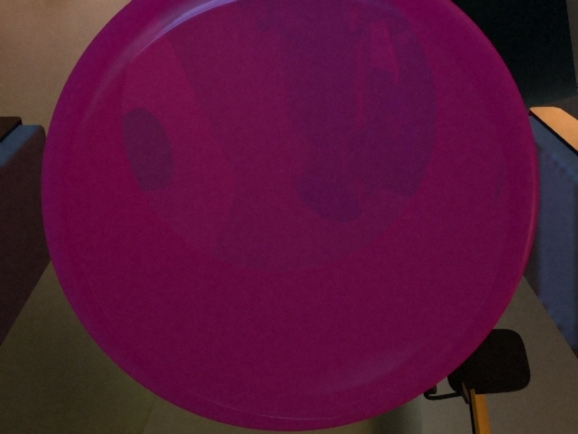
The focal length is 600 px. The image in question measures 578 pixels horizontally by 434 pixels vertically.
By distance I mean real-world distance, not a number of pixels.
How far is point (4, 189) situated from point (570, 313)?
0.066 metres

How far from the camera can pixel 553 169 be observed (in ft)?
0.231

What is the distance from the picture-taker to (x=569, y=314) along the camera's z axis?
0.221 ft

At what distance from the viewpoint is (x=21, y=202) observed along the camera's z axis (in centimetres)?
7.5

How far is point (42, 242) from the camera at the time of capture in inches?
3.20

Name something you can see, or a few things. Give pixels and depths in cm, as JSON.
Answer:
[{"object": "pink plastic cup", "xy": [265, 297], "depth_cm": 6.9}]

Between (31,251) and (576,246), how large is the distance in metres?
0.065

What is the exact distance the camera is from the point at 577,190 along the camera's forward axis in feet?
0.213

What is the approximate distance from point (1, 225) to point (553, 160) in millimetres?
64

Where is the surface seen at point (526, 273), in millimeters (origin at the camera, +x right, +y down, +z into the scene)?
(31, 7, 79)

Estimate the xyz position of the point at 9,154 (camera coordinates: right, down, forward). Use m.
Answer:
(-0.034, -0.008, 0.073)

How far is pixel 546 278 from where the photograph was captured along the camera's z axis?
7.3cm

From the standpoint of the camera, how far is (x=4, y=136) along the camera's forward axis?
0.077 m

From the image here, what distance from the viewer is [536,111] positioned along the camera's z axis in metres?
0.083

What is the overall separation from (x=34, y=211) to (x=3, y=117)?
0.048 feet
